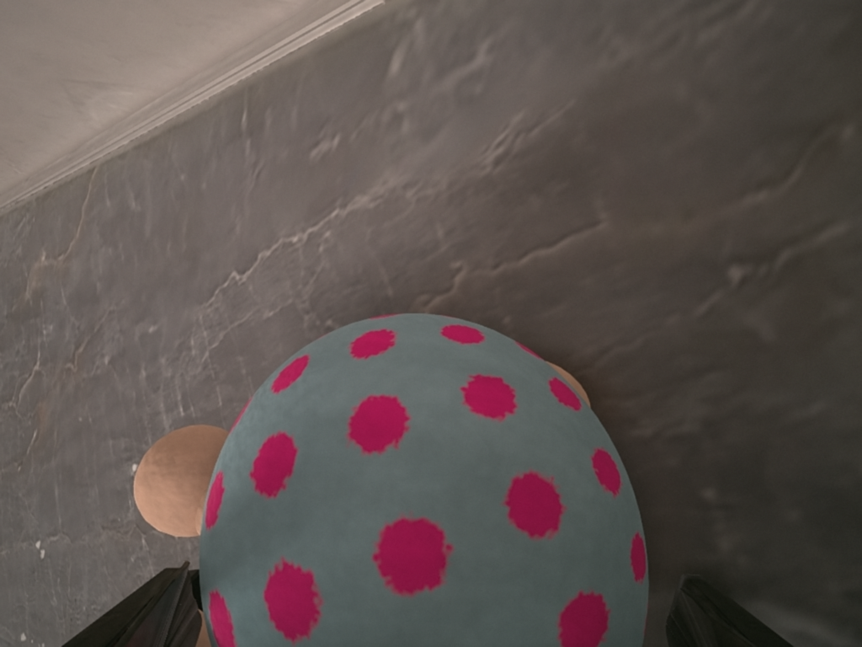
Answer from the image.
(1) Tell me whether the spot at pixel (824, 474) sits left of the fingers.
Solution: no
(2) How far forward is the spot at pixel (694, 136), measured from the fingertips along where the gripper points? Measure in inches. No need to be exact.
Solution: 2 inches
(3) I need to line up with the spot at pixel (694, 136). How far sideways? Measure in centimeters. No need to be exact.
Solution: 6 centimeters to the right
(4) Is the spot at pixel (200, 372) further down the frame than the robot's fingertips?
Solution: no
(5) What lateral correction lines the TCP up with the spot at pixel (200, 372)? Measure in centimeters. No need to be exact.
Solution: 10 centimeters to the left
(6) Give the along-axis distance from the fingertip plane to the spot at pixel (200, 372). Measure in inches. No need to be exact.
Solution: 5 inches
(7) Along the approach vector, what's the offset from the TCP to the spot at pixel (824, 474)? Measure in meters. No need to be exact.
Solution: 0.01 meters
